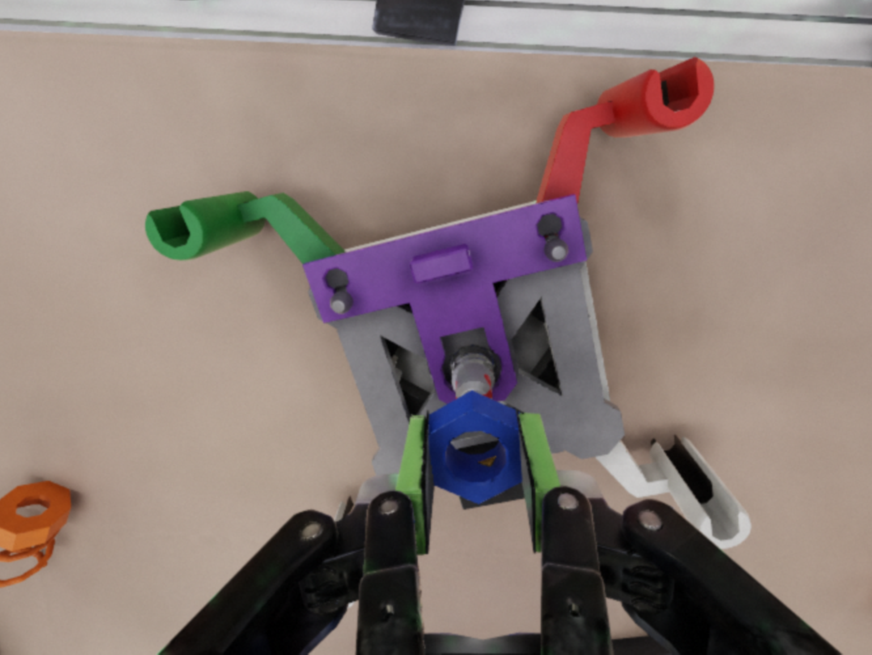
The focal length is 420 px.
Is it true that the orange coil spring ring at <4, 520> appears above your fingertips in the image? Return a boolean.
False
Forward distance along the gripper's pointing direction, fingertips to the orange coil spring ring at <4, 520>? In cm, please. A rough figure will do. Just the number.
7
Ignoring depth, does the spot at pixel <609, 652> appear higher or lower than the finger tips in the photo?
Lower
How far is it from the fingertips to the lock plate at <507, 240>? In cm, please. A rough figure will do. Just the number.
8
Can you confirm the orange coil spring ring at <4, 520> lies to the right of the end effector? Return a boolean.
False
